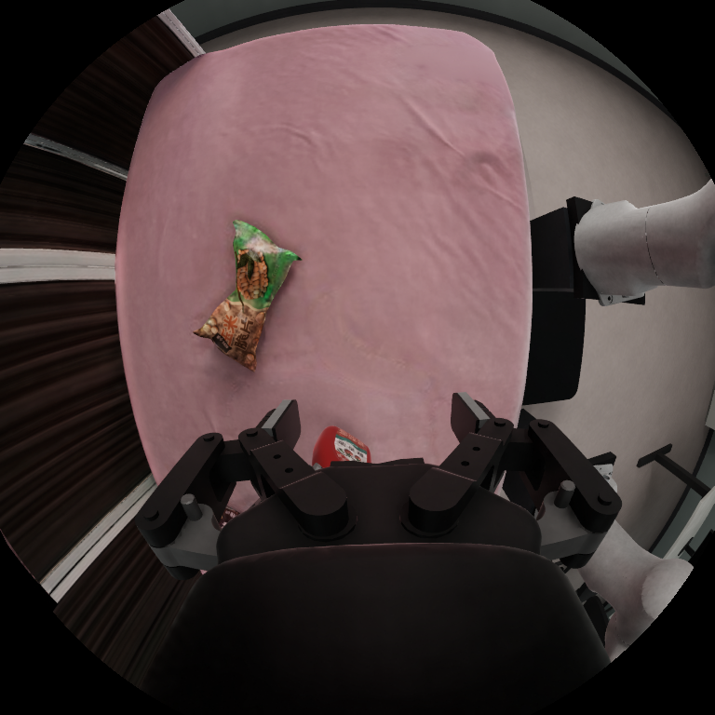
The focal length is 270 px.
**Question:** Which of the point at (176,399) or the point at (175,585) is the shorter distance from the camera?
**Answer:** the point at (176,399)

**Question:** Between the point at (97,219) and the point at (176,399), how far is it? Round it.
**Answer:** roughly 49 centimetres

**Question:** How far into the scene is the point at (240,135), counting from the camera? Round it.
**Answer:** The camera is 31 centimetres from the point at (240,135).

